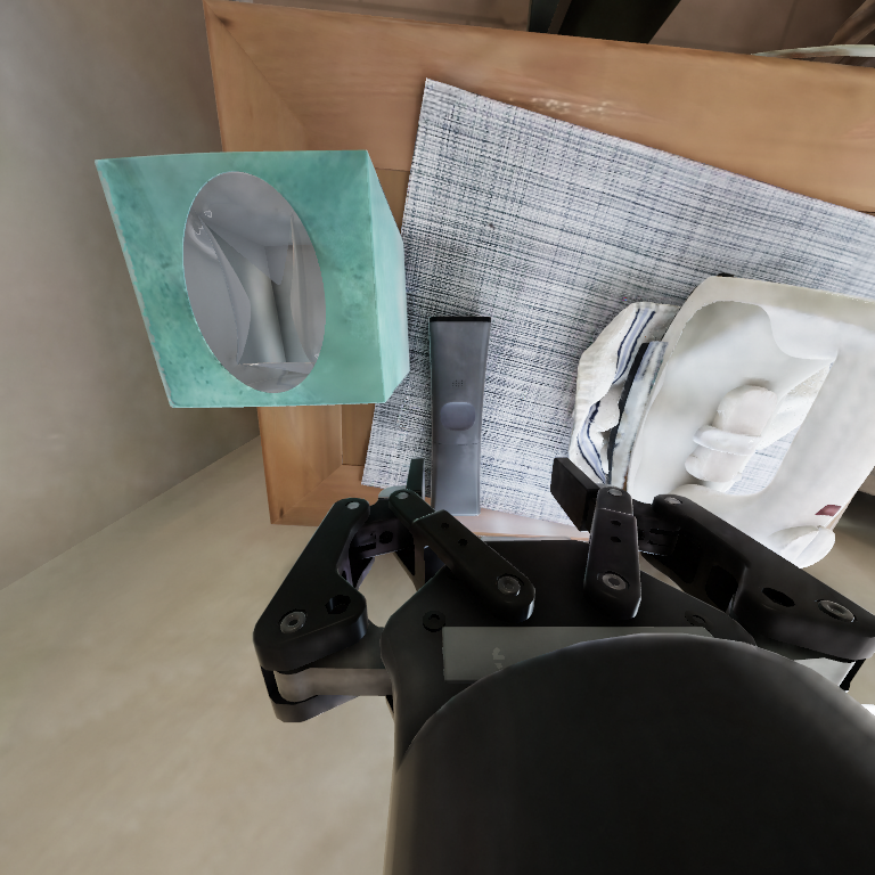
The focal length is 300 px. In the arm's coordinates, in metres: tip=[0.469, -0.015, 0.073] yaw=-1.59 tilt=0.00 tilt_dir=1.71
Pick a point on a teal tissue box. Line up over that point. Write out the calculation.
Teal tissue box: pixel (287, 231)
Spot straight below the gripper: (467, 417)
Error right in the image: about -0.097 m
Error up in the image: about 0.116 m
Image right, in the arm's axes = (cos(yaw), sin(yaw)) = (cos(-1.59), sin(-1.59)) = (-0.019, -1.000)
Image up, in the arm's axes = (-sin(yaw), cos(yaw)) = (1.000, -0.019)
Move = error right * image right + error up * image up = -0.097 * (-0.019, -1.000) + 0.116 * (1.000, -0.019) = (0.118, 0.095) m
Target = tip + move = (0.469, -0.015) + (0.118, 0.095) = (0.587, 0.080) m
Distance to move = sqrt(0.118^2 + 0.095^2) = 0.151 m
Lined up before the move (within 0.02 m)? 0.151 >= 0.02, so no
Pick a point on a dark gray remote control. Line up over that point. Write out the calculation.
Dark gray remote control: pixel (452, 383)
Spot straight below the gripper: (467, 417)
Error right in the image: about -0.014 m
Error up in the image: about 0.031 m
Image right, in the arm's axes = (cos(yaw), sin(yaw)) = (cos(-1.59), sin(-1.59)) = (-0.019, -1.000)
Image up, in the arm's axes = (-sin(yaw), cos(yaw)) = (1.000, -0.019)
Move = error right * image right + error up * image up = -0.014 * (-0.019, -1.000) + 0.031 * (1.000, -0.019) = (0.031, 0.013) m
Target = tip + move = (0.469, -0.015) + (0.031, 0.013) = (0.500, -0.002) m
Distance to move = sqrt(0.031^2 + 0.013^2) = 0.034 m
Lined up before the move (within 0.02 m)? 0.034 >= 0.02, so no
